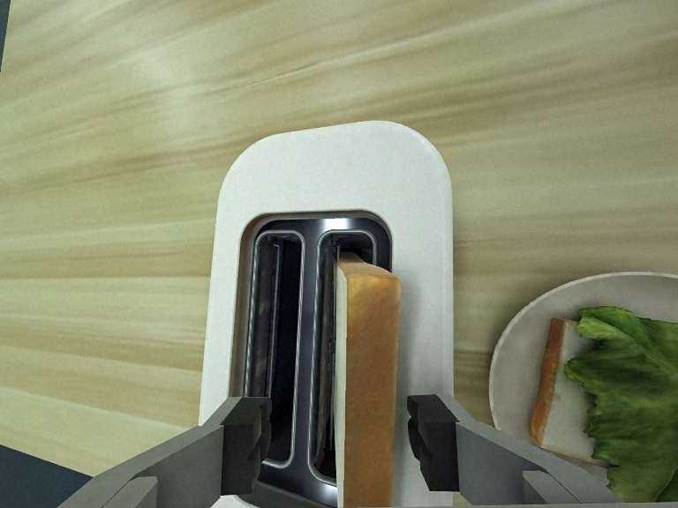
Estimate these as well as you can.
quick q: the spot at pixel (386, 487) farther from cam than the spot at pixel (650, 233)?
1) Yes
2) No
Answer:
2
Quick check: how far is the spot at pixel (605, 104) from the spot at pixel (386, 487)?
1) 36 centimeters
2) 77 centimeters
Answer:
1
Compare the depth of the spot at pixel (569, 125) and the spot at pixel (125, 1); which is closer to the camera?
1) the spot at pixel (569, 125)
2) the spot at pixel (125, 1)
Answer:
1
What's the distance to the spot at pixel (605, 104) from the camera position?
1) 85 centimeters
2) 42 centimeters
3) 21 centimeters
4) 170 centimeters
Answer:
3
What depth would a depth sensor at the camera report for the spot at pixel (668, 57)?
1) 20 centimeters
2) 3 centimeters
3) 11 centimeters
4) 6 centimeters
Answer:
1
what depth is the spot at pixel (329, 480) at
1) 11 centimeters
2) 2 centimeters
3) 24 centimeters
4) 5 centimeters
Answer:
1
